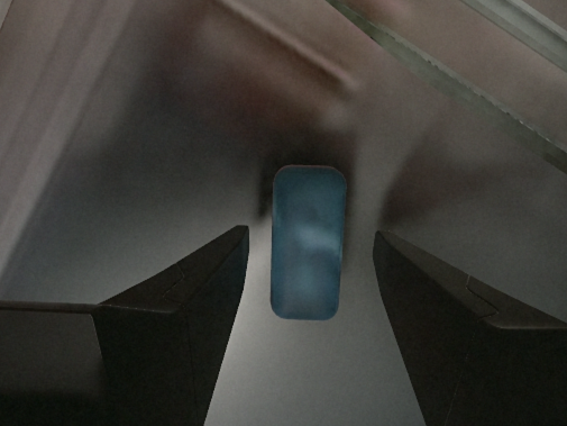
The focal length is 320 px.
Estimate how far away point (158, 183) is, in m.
0.118
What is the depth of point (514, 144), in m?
0.111
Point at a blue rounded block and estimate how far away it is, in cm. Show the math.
Position in the image: (311, 260)
Endpoints: (304, 320), (310, 165)
Size in the image = √((310 - 304)² + (320 - 165)²) = 155 px
Actual size ≈ 5.1 cm
Depth = focal length × actual size / size in the image = 320 × 5.1 / 155 = 10.5 cm
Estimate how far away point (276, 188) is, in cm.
10.1
